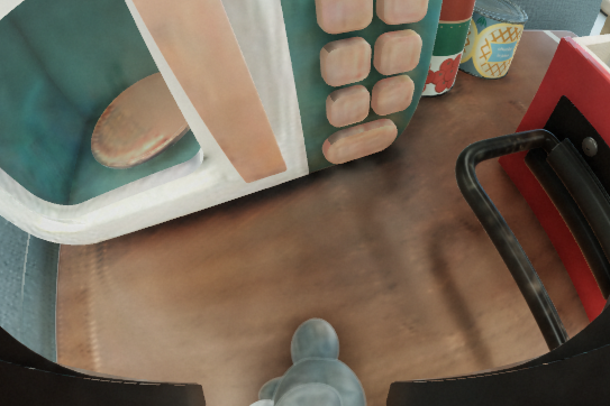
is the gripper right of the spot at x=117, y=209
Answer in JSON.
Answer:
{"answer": true}
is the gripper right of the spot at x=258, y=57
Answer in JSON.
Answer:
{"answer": true}
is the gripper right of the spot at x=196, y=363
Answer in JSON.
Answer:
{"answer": true}
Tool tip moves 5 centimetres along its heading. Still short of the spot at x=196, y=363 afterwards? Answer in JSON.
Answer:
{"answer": false}
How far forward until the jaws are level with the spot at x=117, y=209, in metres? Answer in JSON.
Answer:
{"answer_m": 0.051}
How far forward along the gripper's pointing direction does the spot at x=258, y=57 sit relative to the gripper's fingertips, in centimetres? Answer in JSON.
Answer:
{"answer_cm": 1.5}
